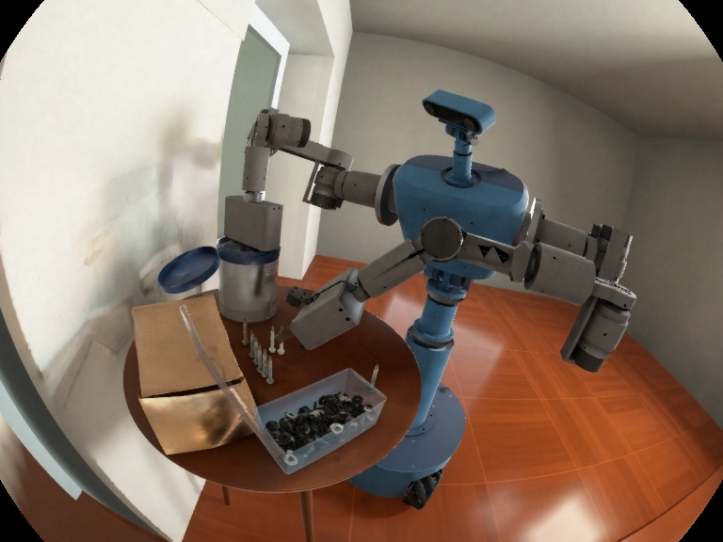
For this image, determine the depth of the surface at <421, 429>. approx. 946 millimeters
how far apart the clear plastic washer box at pixel <316, 390> and the surface at <221, 252> approx. 320 millimeters
Which lies at the greater depth: the clear plastic washer box at pixel <316, 390> or the surface at <239, 278>? the surface at <239, 278>
Tell me which of the surface at <400, 444> and the surface at <221, 252> sits nearer to the lens. the surface at <221, 252>
i need the depth for the surface at <457, 96> approx. 444 millimeters
How far away from the viewer does the surface at <473, 274> sit? approx. 666 millimeters
If I drew a straight line from the surface at <457, 96> to the surface at <473, 274>, how long would it be? approx. 410 millimeters
What's the straight distance from the surface at <509, 178> over to the surface at <421, 429>? approx. 893 millimeters
